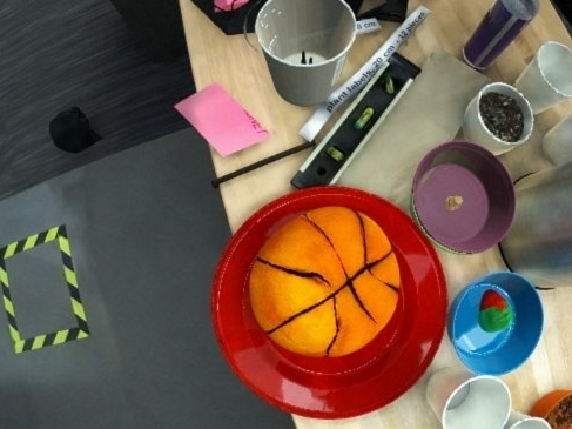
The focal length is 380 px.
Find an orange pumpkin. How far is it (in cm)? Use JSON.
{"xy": [305, 283], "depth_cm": 31.2}
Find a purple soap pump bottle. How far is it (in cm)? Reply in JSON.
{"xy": [517, 17], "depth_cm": 34.8}
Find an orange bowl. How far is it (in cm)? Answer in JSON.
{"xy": [543, 404], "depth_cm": 39.0}
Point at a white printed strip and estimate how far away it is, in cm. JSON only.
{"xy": [412, 20], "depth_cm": 46.8}
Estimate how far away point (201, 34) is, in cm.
46.3
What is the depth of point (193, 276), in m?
1.375
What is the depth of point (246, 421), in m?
1.292
